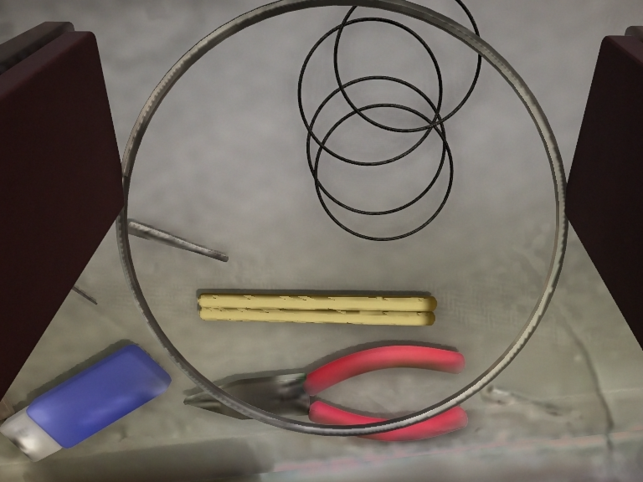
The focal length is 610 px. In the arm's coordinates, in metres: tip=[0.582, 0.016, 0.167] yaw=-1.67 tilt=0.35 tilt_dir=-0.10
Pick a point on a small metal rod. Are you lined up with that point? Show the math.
Small metal rod: pixel (133, 226)
Going straight down, the gripper lands at: (346, 107)
Gap right in the image ≈ -0.094 m
Gap up in the image ≈ -0.054 m
Image right, in the arm's axes = (cos(yaw), sin(yaw)) = (cos(-1.67), sin(-1.67)) = (-0.099, -0.995)
Image up, in the arm's axes = (-sin(yaw), cos(yaw)) = (0.995, -0.099)
Move = gap right * image right + gap up * image up = -0.094 * (-0.099, -0.995) + (-0.054) * (0.995, -0.099) = (-0.044, 0.099) m
New position = tip + move = (0.582, 0.016) + (-0.044, 0.099) = (0.538, 0.115) m
Length of the move = sqrt((-0.044)^2 + 0.099^2) = 0.108 m
Lined up (within 0.02 m)? 0.108 >= 0.02, so no
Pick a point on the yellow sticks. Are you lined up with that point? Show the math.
Yellow sticks: pixel (237, 306)
Going straight down, the gripper lands at: (346, 107)
Gap right in the image ≈ -0.048 m
Gap up in the image ≈ -0.090 m
Image right, in the arm's axes = (cos(yaw), sin(yaw)) = (cos(-1.67), sin(-1.67)) = (-0.099, -0.995)
Image up, in the arm's axes = (-sin(yaw), cos(yaw)) = (0.995, -0.099)
Move = gap right * image right + gap up * image up = -0.048 * (-0.099, -0.995) + (-0.090) * (0.995, -0.099) = (-0.085, 0.057) m
New position = tip + move = (0.582, 0.016) + (-0.085, 0.057) = (0.497, 0.073) m
Length of the move = sqrt((-0.085)^2 + 0.057^2) = 0.102 m
Lined up (within 0.02 m)? 0.102 >= 0.02, so no
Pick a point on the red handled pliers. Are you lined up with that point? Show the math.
Red handled pliers: pixel (264, 391)
Going straight down, the gripper lands at: (346, 107)
Gap right in the image ≈ -0.036 m
Gap up in the image ≈ -0.134 m
Image right, in the arm's axes = (cos(yaw), sin(yaw)) = (cos(-1.67), sin(-1.67)) = (-0.099, -0.995)
Image up, in the arm's axes = (-sin(yaw), cos(yaw)) = (0.995, -0.099)
Move = gap right * image right + gap up * image up = -0.036 * (-0.099, -0.995) + (-0.134) * (0.995, -0.099) = (-0.130, 0.049) m
New position = tip + move = (0.582, 0.016) + (-0.130, 0.049) = (0.452, 0.065) m
Length of the move = sqrt((-0.130)^2 + 0.049^2) = 0.139 m
Lined up (within 0.02 m)? 0.139 >= 0.02, so no
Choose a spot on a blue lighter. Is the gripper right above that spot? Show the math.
Blue lighter: pixel (110, 379)
Going straight down, the gripper lands at: (346, 107)
Gap right in the image ≈ -0.109 m
Gap up in the image ≈ -0.128 m
Image right, in the arm's axes = (cos(yaw), sin(yaw)) = (cos(-1.67), sin(-1.67)) = (-0.099, -0.995)
Image up, in the arm's axes = (-sin(yaw), cos(yaw)) = (0.995, -0.099)
Move = gap right * image right + gap up * image up = -0.109 * (-0.099, -0.995) + (-0.128) * (0.995, -0.099) = (-0.117, 0.121) m
New position = tip + move = (0.582, 0.016) + (-0.117, 0.121) = (0.465, 0.137) m
Length of the move = sqrt((-0.117)^2 + 0.121^2) = 0.168 m
Lined up (within 0.02 m)? 0.168 >= 0.02, so no
